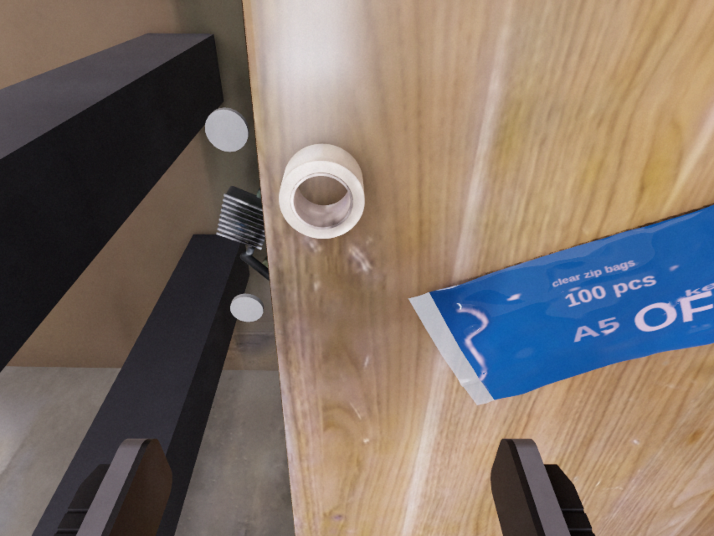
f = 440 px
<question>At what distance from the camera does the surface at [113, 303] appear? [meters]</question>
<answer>approximately 1.364 m</answer>
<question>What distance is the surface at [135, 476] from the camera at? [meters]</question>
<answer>approximately 0.098 m</answer>
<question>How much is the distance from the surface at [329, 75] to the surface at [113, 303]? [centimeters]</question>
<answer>approximately 140.1 cm</answer>
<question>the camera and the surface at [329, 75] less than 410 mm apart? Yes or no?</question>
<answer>yes</answer>
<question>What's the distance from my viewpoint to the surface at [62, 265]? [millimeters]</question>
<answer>approximately 431 mm</answer>
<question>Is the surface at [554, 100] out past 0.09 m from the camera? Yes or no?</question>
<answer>yes</answer>
